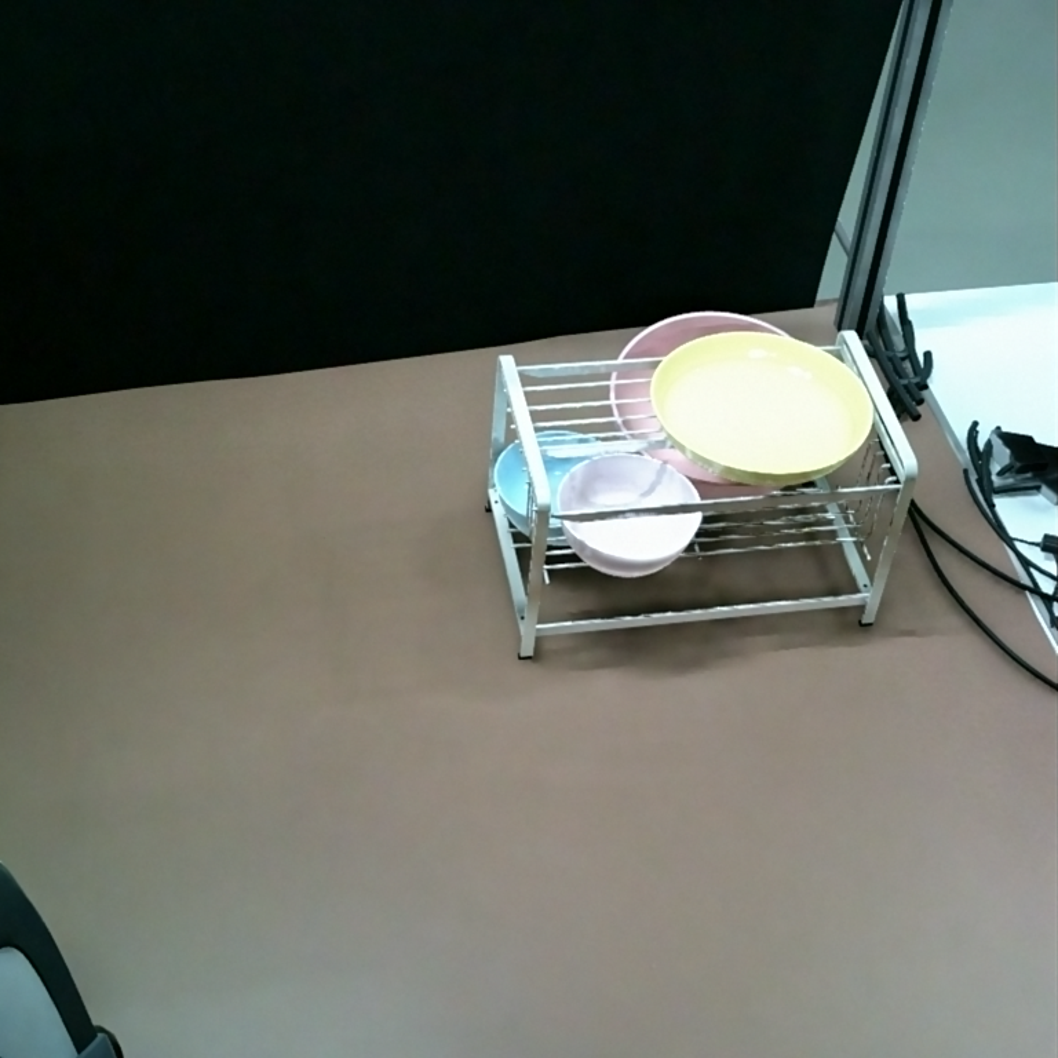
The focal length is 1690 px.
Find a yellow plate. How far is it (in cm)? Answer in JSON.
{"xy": [780, 436], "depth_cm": 139.6}
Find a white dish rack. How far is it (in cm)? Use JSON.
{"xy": [522, 608], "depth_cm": 143.8}
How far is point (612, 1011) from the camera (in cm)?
121.2
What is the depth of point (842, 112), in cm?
161.5
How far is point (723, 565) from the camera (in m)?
1.529
